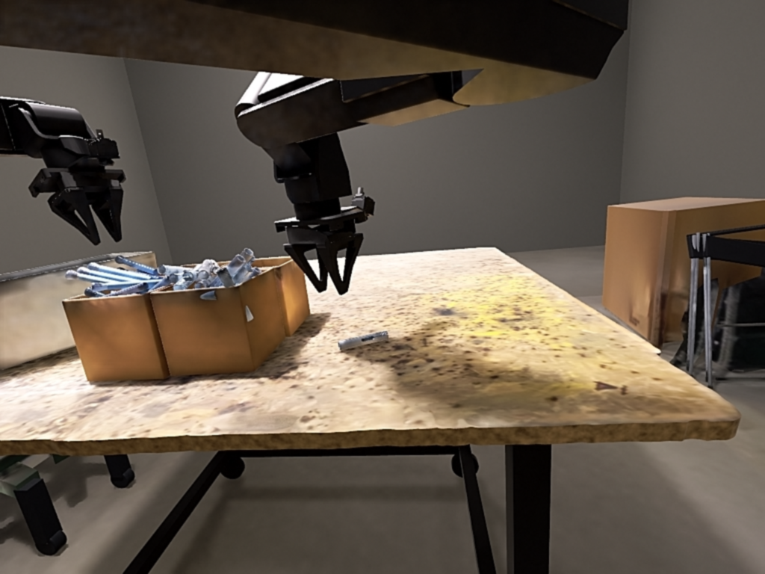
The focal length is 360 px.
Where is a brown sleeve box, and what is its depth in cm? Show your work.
Location: (196, 349)
Edges: (213, 287), (228, 372)
Size in the image = √((228 - 213)² + (372 - 287)²) = 86 px
Actual size ≈ 11.0 cm
Depth = focal length · actual size / size in the image = 360 · 11.0 / 86 = 46.0 cm
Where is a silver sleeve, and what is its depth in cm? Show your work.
Location: (377, 336)
Edges: (338, 345), (387, 334)
Size in the image = √((387 - 338)² + (345 - 334)²) = 50 px
Actual size ≈ 7.0 cm
Depth = focal length · actual size / size in the image = 360 · 7.0 / 50 = 50.4 cm
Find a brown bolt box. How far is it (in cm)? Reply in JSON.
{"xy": [128, 350], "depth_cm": 44.2}
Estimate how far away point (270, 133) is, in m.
0.36
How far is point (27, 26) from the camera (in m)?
0.10
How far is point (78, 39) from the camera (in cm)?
11.3
